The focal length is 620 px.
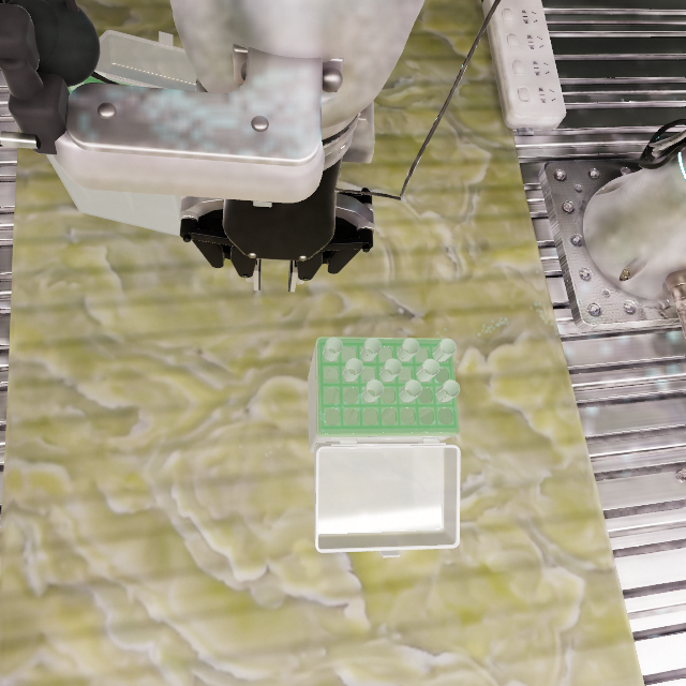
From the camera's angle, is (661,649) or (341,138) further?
(661,649)

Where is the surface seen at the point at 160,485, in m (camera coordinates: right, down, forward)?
(-0.181, 0.141, 0.612)

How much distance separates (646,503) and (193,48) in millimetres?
658

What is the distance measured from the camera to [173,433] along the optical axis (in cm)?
62.9

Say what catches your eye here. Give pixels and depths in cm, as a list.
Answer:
- white power strip [531, 66]: 80.4 cm

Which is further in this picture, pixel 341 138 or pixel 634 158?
pixel 634 158

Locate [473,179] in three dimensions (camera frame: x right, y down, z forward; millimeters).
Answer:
(163, -205, 771)

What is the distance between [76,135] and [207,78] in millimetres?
68

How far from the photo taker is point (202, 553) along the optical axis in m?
0.598

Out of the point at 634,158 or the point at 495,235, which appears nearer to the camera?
the point at 495,235

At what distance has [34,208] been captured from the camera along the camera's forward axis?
0.683m

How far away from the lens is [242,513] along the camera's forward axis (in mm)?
614

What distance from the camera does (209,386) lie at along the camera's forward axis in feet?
2.128

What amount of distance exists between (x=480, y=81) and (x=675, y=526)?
59.5 centimetres

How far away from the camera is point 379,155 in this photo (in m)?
0.764

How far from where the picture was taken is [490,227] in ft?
2.472

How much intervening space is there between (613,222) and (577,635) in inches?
17.60

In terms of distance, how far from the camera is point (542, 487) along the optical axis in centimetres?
66.3
